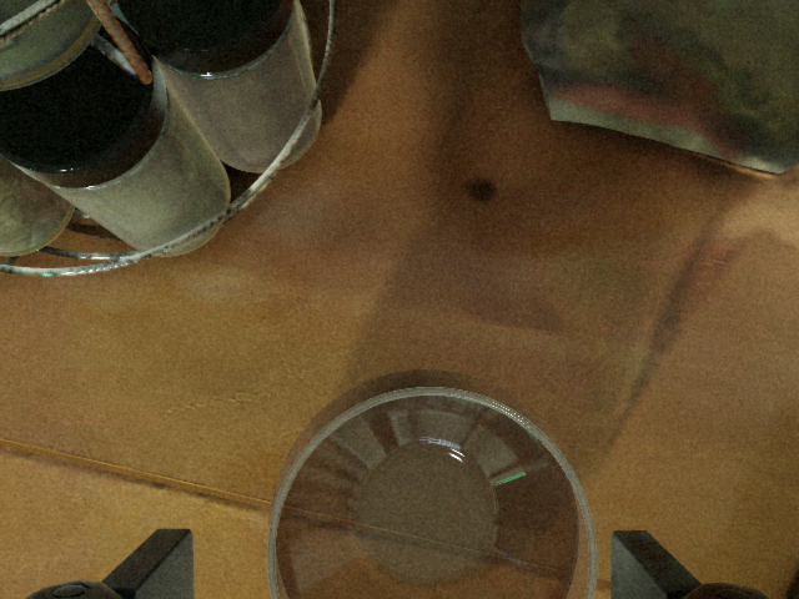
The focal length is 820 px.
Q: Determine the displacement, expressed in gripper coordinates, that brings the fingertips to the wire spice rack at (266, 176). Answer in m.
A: left: 0.042 m, up: 0.096 m, forward: 0.077 m
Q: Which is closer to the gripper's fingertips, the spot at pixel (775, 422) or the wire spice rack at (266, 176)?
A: the wire spice rack at (266, 176)
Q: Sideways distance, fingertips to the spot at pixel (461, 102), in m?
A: right: 0.023 m
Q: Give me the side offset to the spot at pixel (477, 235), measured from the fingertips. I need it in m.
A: right: 0.028 m
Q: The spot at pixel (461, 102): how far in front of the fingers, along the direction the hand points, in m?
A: 0.130 m
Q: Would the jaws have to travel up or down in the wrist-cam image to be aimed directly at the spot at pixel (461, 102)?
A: up
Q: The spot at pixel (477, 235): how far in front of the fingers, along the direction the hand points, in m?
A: 0.120 m
